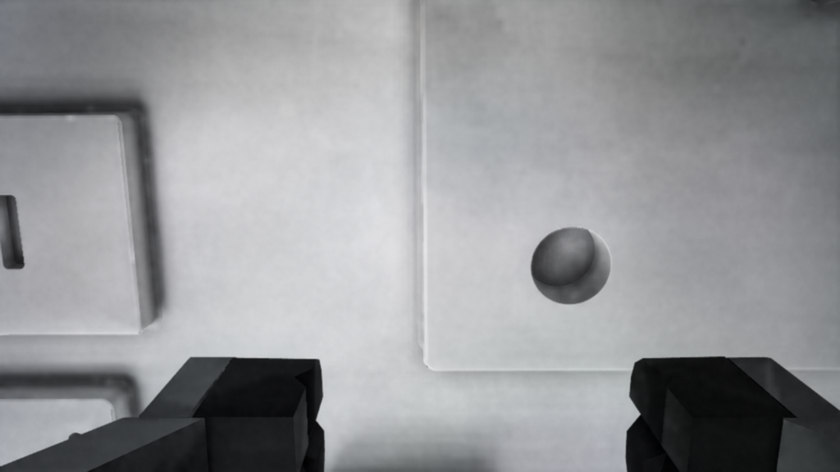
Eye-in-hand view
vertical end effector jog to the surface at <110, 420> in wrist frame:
down 4cm
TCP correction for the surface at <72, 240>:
left 8cm; up 1cm
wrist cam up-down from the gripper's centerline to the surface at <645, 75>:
up 4cm
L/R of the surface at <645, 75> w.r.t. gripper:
right
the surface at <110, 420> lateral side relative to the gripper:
left
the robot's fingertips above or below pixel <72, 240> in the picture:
below
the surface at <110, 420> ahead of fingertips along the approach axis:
7cm
